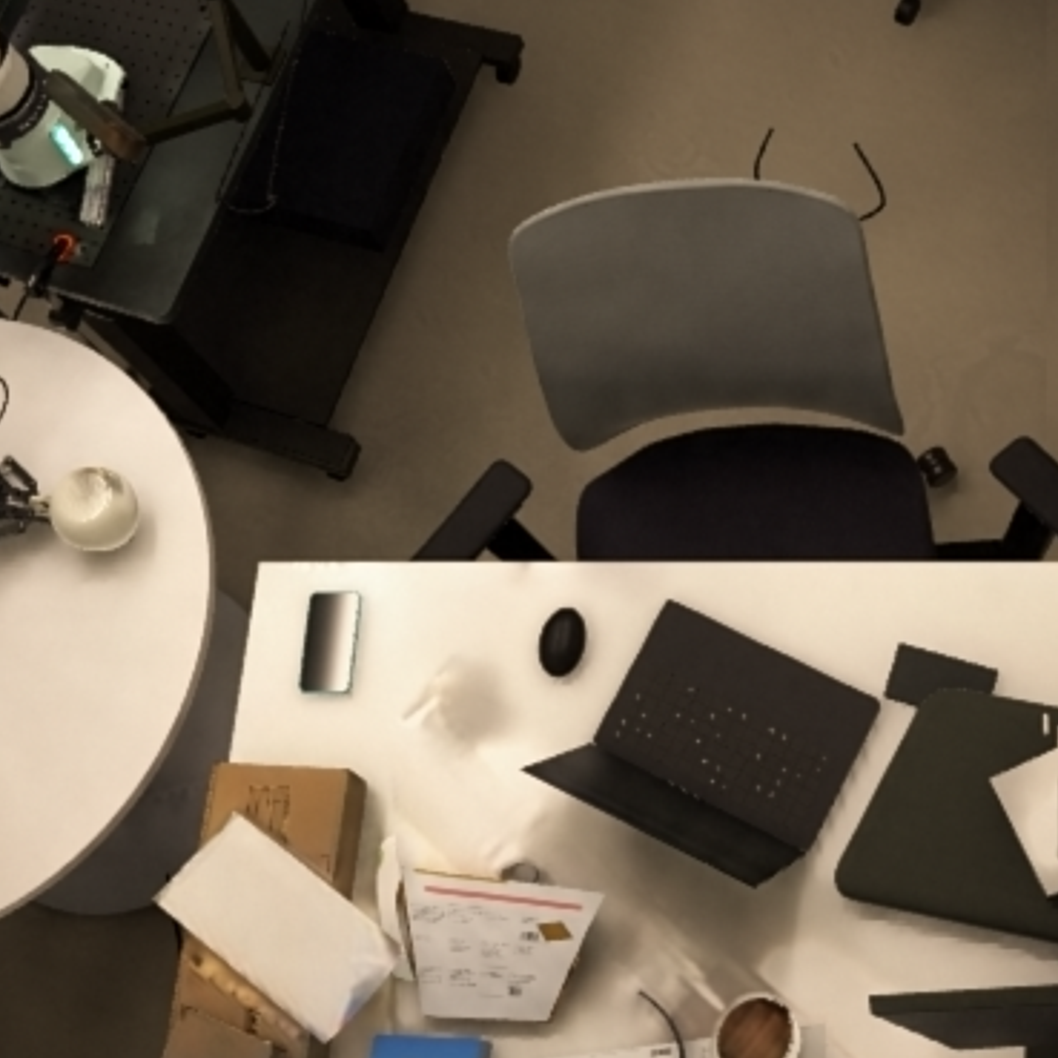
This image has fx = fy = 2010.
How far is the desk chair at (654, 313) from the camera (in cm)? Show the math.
Actual span: about 44.0 cm
Edges: (524, 321), (876, 302)
Apparent span = sqrt((876 - 524)^2 + (321 - 302)^2) = 353 px
Distance from the camera = focal length * actual span / apparent span = 2010 * 44.0 / 353 = 250.5 cm
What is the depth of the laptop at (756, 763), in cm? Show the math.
Actual span: about 30.3 cm
Edges: (616, 694), (834, 802)
Apparent span = sqrt((834 - 616)^2 + (802 - 694)^2) = 243 px
Distance from the camera = focal length * actual span / apparent span = 2010 * 30.3 / 243 = 250.6 cm
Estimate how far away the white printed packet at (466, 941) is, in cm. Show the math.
Actual span: about 25.6 cm
Edges: (378, 917), (572, 971)
Apparent span = sqrt((572 - 378)^2 + (971 - 917)^2) = 201 px
Distance from the camera = focal length * actual span / apparent span = 2010 * 25.6 / 201 = 256.0 cm
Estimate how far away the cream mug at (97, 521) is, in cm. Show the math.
Actual span: about 11.7 cm
Edges: (66, 474), (114, 547)
Apparent span = sqrt((114 - 66)^2 + (547 - 474)^2) = 87 px
Distance from the camera = focal length * actual span / apparent span = 2010 * 11.7 / 87 = 270.3 cm
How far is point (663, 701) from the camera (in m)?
2.51
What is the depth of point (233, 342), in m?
3.58
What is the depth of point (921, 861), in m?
2.34
